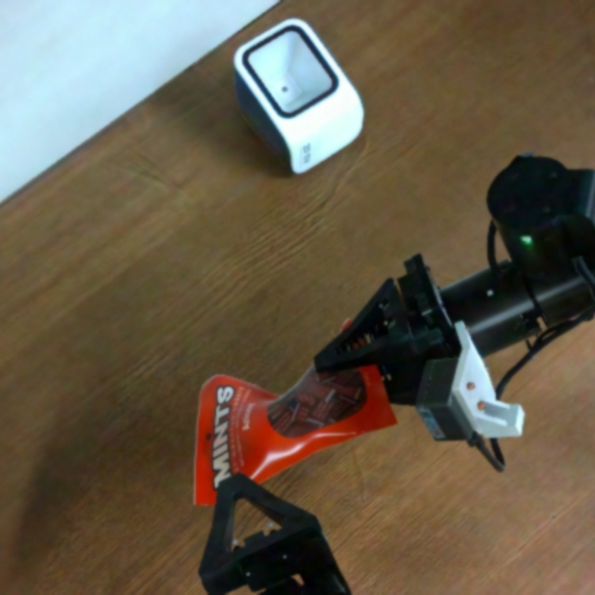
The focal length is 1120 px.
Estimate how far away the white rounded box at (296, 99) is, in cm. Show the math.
Real size ≈ 13.8 cm
Opposite edges: (254, 38), (333, 153)
Size in the image = sqrt((333 - 254)^2 + (153 - 38)^2) = 140 px
Distance = focal length * real size / size in the image = 1120 * 13.8 / 140 = 110.4 cm
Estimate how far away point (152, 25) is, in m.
1.112
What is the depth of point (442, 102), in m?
1.157
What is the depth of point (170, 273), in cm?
108.5
